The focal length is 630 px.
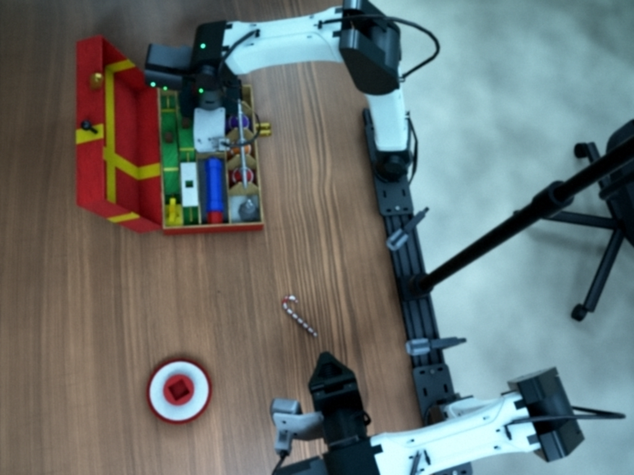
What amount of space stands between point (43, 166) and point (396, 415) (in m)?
0.802

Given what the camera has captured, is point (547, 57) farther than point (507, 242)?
Yes

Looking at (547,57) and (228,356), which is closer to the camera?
(228,356)

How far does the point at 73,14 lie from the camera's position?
128.4cm

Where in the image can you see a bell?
(248, 208)

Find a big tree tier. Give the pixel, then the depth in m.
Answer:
(168, 171), 1.183 m

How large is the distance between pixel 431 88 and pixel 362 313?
1288 mm

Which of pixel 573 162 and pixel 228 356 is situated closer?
pixel 228 356

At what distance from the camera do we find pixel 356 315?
120.1 centimetres

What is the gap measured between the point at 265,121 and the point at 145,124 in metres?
0.237

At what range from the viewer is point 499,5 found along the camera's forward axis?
2.411m

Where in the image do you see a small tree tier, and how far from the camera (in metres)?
(189, 193), 1.155 metres

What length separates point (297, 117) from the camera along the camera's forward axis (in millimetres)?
1301

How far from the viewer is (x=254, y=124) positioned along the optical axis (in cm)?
123.5

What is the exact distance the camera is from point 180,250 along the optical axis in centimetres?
118.1

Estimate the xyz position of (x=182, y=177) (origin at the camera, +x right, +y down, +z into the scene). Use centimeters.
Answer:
(-24.6, -10.9, 116.2)

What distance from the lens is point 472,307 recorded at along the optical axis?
2.038 m

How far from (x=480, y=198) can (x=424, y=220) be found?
221 mm

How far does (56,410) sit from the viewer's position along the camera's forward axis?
3.499 ft

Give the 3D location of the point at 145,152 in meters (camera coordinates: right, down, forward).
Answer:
(-0.321, -0.160, 1.191)

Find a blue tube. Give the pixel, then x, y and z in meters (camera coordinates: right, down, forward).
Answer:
[212, 166], at (-0.198, -0.134, 1.198)

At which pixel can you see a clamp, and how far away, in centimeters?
[395,245], 122.3 centimeters
